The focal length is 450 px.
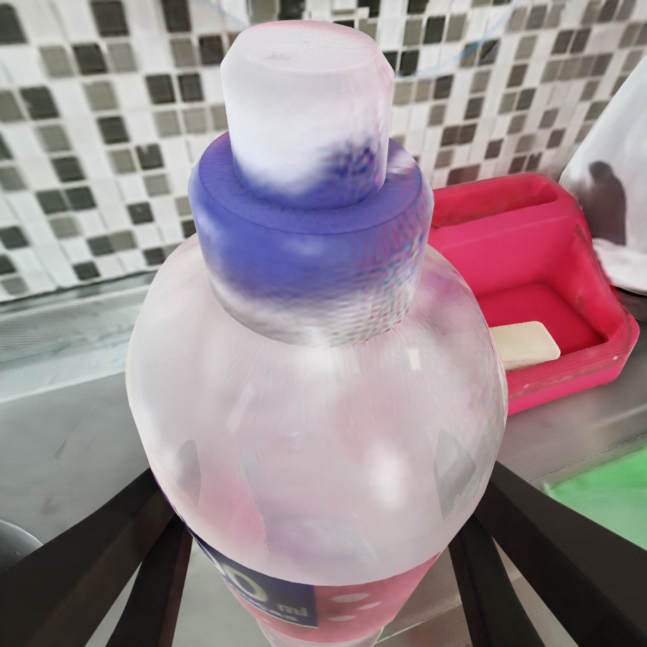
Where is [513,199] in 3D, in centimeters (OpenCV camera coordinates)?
(15.2, -9.9, 36.0)

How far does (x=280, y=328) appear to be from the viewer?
0.160ft

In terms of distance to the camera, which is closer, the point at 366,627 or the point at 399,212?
the point at 399,212

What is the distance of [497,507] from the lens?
7.6 cm

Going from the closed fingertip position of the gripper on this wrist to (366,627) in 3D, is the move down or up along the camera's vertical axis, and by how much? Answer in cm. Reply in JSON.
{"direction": "down", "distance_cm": 3.4}

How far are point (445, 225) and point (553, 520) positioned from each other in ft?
1.028

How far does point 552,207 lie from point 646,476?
18.9 centimetres

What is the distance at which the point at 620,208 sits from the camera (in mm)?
306

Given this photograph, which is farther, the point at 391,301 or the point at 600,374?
the point at 600,374

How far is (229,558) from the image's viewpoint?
65 mm

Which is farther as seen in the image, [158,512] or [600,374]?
[600,374]

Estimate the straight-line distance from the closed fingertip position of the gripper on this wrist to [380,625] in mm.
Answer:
41

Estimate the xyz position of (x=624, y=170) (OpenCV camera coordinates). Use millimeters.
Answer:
(200, -102, 299)

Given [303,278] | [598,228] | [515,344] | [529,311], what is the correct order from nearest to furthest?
[303,278] < [515,344] < [598,228] < [529,311]

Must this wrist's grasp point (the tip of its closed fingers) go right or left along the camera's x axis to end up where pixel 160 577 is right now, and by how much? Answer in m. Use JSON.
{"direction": "left", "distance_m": 0.031}

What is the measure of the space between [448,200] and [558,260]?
0.347ft

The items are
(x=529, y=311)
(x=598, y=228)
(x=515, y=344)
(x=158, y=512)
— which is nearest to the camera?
(x=158, y=512)

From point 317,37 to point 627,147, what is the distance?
334mm

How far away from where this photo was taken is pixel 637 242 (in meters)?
0.303

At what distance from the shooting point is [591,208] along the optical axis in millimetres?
330

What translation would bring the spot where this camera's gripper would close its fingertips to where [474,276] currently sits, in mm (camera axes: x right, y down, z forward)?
(117, -68, 234)

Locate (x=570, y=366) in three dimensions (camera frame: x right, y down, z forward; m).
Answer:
(0.162, 0.028, 0.295)

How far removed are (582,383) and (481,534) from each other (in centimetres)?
26.1

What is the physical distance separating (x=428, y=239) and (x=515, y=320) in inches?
4.09

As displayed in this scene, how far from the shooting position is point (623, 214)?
0.306 meters

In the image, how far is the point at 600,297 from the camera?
333 millimetres

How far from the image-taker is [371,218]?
0.140ft
